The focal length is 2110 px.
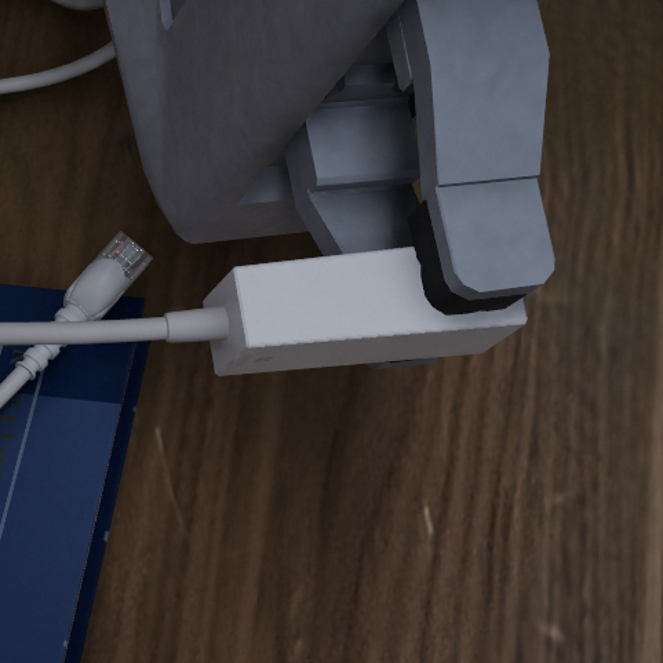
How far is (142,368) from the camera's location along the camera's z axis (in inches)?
23.20

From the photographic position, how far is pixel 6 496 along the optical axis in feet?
1.783

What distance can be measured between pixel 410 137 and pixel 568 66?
27.4 cm

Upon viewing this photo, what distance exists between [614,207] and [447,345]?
0.902 ft

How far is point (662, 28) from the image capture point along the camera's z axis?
0.662m

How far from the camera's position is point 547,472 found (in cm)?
57.0

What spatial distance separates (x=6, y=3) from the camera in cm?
67.3

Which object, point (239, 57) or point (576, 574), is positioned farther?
point (576, 574)

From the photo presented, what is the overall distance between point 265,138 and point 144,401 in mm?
207

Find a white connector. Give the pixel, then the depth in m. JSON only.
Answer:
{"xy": [332, 323], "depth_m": 0.340}

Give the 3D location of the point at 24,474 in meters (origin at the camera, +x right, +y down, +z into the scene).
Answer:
(-0.080, 0.037, 0.547)

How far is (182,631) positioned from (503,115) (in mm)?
246

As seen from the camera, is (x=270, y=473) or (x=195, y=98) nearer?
(x=195, y=98)

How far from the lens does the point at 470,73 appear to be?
1.090ft

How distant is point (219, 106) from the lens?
1.325 feet

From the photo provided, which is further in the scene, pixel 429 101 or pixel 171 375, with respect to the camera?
pixel 171 375

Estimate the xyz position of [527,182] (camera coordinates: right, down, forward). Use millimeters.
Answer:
(32, -24, 341)

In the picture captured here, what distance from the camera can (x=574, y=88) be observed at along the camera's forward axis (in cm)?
64.8
